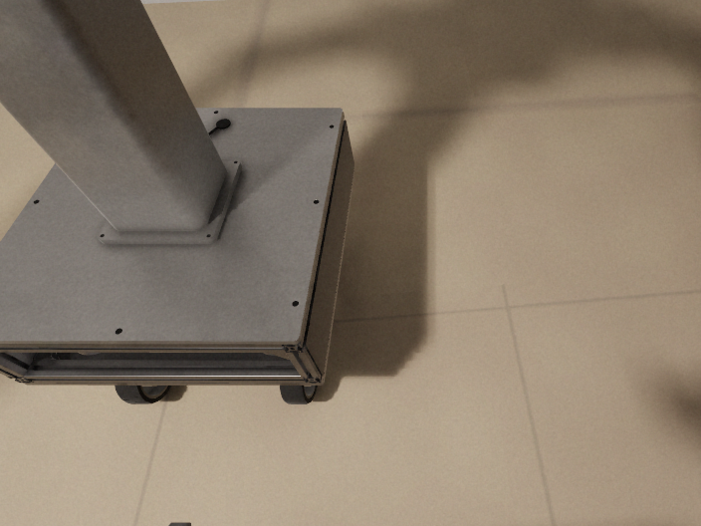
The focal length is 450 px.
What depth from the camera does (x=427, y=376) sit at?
1.018m

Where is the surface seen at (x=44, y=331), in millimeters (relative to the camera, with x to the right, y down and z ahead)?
(-411, 96, 735)

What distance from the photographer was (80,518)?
0.993m

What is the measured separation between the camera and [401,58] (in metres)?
1.776

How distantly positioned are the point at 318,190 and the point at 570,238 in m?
0.754

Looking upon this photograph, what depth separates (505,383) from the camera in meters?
0.973

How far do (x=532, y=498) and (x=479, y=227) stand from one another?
69.5 centimetres

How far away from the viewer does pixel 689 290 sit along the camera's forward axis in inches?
39.80

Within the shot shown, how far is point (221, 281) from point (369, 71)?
4.270 feet

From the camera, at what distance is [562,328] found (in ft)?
3.347

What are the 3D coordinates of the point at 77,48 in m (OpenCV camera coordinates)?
(-0.274, -0.227, 0.546)

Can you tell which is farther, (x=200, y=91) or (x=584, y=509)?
(x=200, y=91)

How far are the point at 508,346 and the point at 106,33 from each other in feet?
2.991

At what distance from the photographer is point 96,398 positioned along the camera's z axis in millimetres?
1139

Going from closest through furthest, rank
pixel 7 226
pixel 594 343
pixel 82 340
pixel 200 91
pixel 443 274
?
pixel 82 340 < pixel 594 343 < pixel 443 274 < pixel 7 226 < pixel 200 91

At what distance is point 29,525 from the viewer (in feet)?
3.298

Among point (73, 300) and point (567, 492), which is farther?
point (567, 492)

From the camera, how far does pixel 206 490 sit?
0.974 m

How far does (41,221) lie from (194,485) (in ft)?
1.853

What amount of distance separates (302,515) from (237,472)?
164mm

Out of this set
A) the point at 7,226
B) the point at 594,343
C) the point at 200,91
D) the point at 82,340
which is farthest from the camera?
the point at 200,91

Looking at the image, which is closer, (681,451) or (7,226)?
(681,451)

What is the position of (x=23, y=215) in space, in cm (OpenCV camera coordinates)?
(-52.5, -8.0, 88.5)
